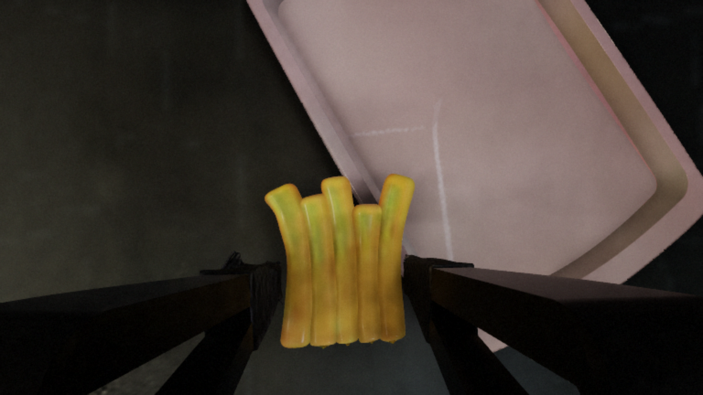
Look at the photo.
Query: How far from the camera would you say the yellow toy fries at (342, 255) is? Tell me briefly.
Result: Depth: 0.104 metres.
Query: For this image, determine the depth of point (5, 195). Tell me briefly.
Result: About 0.142 metres.
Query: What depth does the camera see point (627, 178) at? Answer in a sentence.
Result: Point (627, 178) sits about 0.147 metres away.
